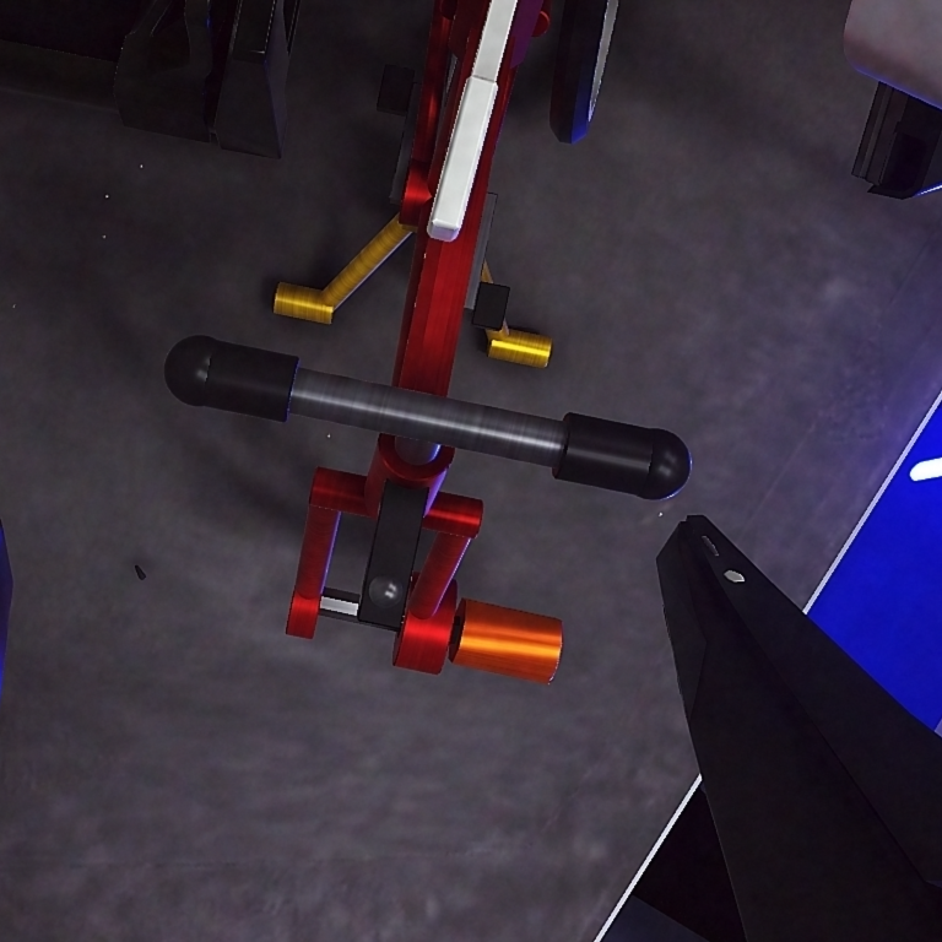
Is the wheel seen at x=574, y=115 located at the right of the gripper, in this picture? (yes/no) yes
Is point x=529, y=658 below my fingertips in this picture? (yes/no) yes
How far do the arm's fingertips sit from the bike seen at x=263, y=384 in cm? 4.4
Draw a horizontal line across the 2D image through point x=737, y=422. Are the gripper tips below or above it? below
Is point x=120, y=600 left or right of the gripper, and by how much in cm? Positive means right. -5.4
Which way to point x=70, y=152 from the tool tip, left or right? left
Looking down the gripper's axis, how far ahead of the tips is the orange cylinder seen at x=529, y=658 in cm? 8.2
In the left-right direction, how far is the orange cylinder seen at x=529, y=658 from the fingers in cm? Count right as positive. 4.1
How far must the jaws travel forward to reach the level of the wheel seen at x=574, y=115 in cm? 15.1
